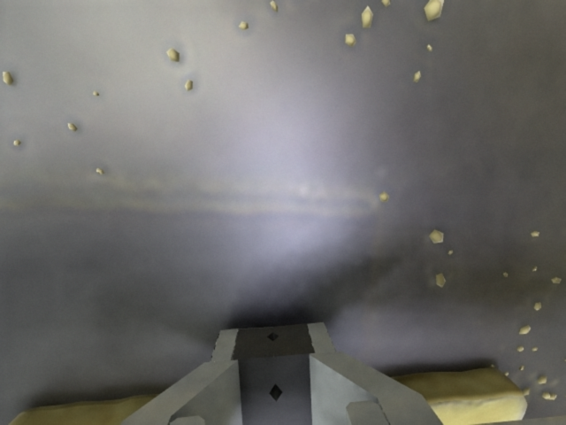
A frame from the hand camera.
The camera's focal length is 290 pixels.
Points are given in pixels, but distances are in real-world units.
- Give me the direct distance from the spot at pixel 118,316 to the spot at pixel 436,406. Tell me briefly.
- My estimate is 3.7 in.
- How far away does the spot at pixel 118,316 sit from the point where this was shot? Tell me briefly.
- Somewhere near 3.2 in.
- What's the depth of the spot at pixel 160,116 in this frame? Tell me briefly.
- The depth is 2.7 in.
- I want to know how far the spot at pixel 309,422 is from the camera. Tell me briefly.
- That's 2.7 in.
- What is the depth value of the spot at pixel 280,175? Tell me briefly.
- About 2.9 in.
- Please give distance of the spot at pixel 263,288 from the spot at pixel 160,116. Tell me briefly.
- Approximately 2.0 in.
